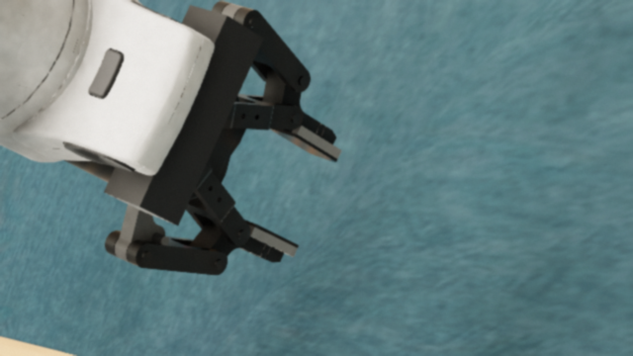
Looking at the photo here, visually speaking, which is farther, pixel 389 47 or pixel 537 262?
pixel 389 47

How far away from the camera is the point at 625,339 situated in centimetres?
106.9

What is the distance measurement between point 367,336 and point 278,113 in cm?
25.2

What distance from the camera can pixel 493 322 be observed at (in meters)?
1.128

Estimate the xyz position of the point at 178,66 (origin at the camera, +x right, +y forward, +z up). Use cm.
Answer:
(-5.7, 82.0, 4.6)

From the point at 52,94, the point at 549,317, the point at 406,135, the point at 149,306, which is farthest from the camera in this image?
the point at 149,306

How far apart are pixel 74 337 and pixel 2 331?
75 millimetres

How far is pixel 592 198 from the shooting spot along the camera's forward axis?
1118 millimetres

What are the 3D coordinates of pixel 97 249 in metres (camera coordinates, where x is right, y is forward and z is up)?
(-0.151, 1.361, -0.050)

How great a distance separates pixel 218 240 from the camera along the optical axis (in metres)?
0.970

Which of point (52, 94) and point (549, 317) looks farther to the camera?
point (549, 317)

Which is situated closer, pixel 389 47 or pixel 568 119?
pixel 568 119

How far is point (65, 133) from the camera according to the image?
83.2cm

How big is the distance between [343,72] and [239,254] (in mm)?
136

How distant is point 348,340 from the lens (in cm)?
119.0

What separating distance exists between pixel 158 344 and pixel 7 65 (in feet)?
1.627

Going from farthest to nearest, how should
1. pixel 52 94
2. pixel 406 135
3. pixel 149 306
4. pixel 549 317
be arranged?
pixel 149 306
pixel 406 135
pixel 549 317
pixel 52 94

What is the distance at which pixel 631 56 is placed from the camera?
3.733 ft

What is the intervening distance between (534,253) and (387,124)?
155mm

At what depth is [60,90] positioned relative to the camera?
836 mm

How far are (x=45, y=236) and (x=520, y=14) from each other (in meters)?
0.399

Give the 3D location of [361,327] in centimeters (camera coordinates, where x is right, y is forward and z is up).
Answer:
(2.7, 118.8, -9.0)

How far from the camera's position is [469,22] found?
122.6 centimetres
